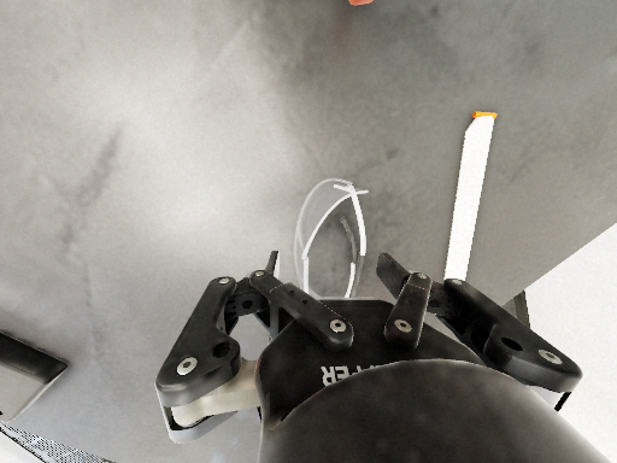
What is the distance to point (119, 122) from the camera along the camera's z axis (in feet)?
0.536

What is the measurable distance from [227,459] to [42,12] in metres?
0.577

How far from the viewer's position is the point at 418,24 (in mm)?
151

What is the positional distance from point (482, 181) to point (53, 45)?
39.2 cm

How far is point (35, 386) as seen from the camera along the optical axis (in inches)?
8.54

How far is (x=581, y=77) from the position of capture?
166mm

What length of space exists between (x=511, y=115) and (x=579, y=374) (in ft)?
0.711

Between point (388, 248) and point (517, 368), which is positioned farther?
point (388, 248)

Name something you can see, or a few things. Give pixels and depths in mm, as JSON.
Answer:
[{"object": "white strip", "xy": [472, 162], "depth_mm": 179}, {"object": "clear safety glasses", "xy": [321, 195], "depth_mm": 158}]

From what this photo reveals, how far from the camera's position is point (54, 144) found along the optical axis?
0.546 ft

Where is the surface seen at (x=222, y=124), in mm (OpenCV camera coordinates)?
(-78, -96, 167)

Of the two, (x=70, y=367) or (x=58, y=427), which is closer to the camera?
(x=70, y=367)

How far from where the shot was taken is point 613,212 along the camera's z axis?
205 mm

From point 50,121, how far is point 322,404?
29.0 centimetres

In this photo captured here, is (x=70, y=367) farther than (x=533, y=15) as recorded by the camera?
Yes

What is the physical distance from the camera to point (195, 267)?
0.676ft

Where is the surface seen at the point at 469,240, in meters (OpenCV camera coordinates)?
(0.177, 0.010, 0.204)

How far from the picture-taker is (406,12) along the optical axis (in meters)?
0.149
